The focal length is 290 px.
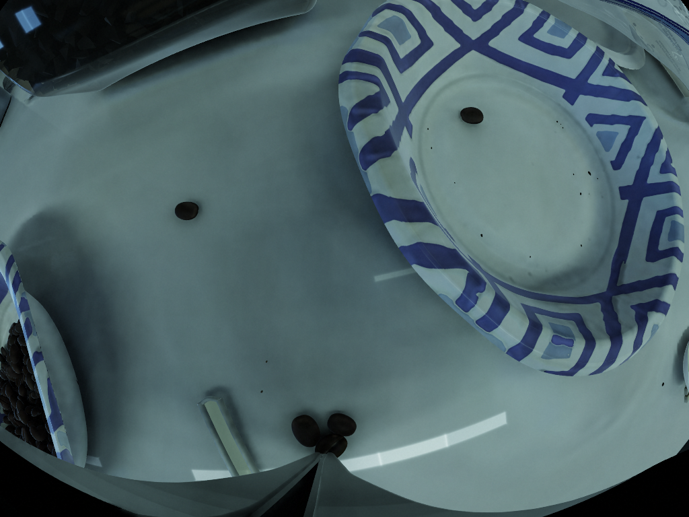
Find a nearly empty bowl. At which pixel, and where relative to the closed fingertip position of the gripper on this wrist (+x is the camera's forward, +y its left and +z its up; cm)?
(592,266), offset (1.4, -10.7, 6.0)

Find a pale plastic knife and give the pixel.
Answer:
(222,437)

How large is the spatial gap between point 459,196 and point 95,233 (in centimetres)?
15.2

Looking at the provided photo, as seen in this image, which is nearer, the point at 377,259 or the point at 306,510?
the point at 306,510

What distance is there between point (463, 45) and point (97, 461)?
0.25 m

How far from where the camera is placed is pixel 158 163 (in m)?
0.10

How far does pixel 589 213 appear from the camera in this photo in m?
0.10

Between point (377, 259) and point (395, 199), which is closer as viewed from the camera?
point (395, 199)

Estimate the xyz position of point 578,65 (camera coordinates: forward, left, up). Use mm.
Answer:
(84, -109, 90)

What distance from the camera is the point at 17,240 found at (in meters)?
0.10

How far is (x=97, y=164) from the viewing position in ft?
0.34

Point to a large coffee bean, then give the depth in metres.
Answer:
[307, 432], 0.081 metres

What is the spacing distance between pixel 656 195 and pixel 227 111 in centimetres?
18.9

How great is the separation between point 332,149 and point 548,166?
0.09 meters

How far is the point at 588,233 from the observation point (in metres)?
0.10

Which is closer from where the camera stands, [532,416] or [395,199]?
[395,199]

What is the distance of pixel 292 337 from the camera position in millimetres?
91

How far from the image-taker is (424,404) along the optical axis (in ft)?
0.29

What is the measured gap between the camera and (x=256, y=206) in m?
0.10

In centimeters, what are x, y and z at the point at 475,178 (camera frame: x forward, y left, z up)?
(9.8, -4.8, 3.0)
